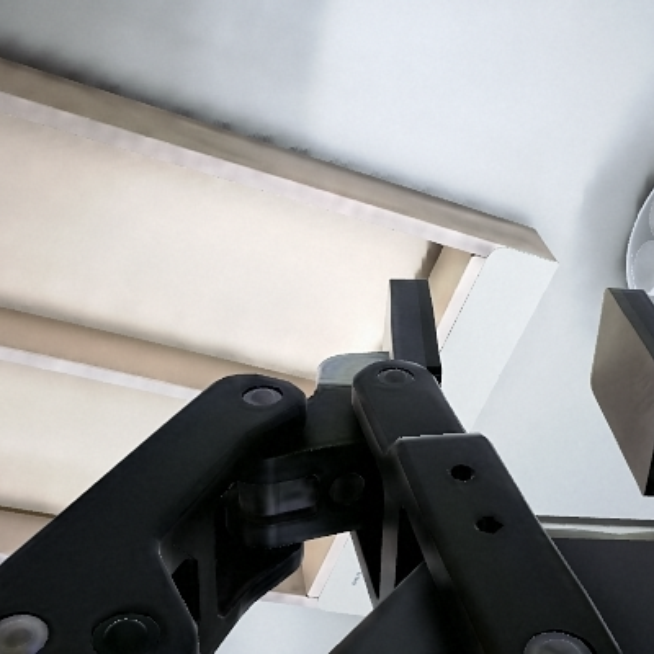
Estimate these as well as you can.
(1) sideways and vertical correction to aim the gripper at the surface at (17, 517)? (in inches) Round it. Digits only. Use signs: + is right and up.
Solution: -6, -6
(2) What's the forward offset of the surface at (17, 517) from the fingertips along the tool axis? (in inches) Round it. Digits only.
Solution: 6
(3) How far forward must the end effector still travel before its fingertips come level with the surface at (602, 447)? (in inches) Round it. Digits only.
Solution: 8
(4) Please say whether the surface at (602, 447) lies to the right of the robot's hand.
Solution: Yes.
(5) Up or down in my own frame, to aim at the surface at (602, 447)?
Solution: down
